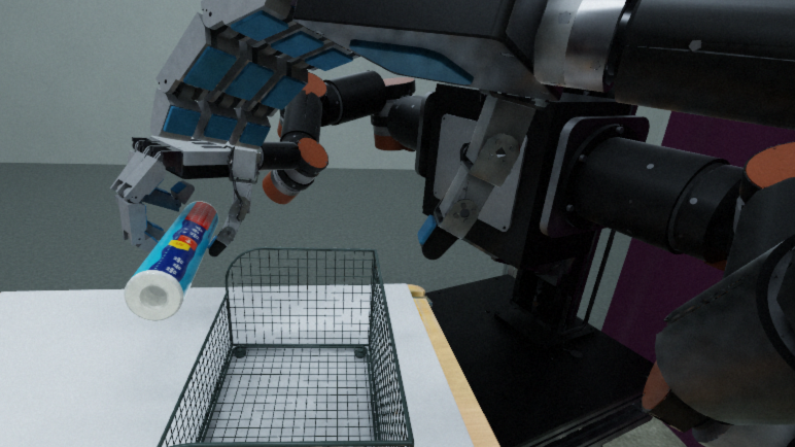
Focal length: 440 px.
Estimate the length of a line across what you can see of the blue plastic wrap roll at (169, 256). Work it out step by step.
Actual span ≈ 6.0 cm
Edge pixels: (155, 246), (194, 276)
Span in pixels = √((194 - 155)² + (276 - 246)²) = 49 px
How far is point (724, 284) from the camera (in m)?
0.213
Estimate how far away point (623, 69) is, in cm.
16.5
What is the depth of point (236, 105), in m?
0.336
